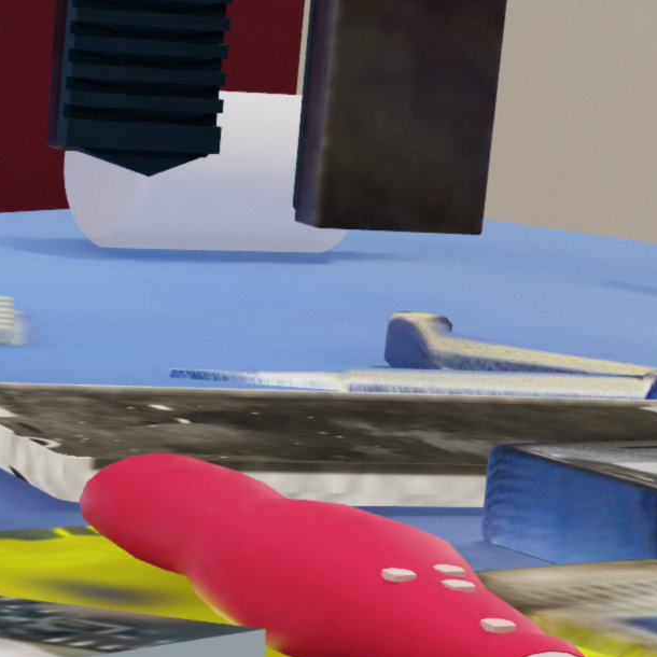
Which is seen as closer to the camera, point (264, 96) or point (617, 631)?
point (617, 631)

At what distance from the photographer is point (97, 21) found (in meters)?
0.52

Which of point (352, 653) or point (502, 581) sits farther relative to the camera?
point (502, 581)

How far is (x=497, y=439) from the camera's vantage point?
1.666ft

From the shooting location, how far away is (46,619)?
33.4cm

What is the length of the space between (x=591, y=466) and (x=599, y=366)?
14.4 centimetres

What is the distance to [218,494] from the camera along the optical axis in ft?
1.19

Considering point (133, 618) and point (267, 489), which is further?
point (267, 489)

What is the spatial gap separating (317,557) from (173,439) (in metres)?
0.14

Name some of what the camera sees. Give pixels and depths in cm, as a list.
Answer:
- circuit board (49, 651): 31.7 cm

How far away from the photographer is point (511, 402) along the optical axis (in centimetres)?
54.5

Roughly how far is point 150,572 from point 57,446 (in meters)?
0.09

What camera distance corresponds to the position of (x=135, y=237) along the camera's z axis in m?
0.75

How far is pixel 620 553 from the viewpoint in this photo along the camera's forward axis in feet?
1.42

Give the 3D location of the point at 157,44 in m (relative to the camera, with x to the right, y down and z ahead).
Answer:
(-0.025, -0.041, 0.525)

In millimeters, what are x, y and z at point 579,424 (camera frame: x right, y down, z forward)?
(37, 14, 530)

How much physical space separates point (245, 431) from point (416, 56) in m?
0.07

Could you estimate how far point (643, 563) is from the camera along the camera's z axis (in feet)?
1.34
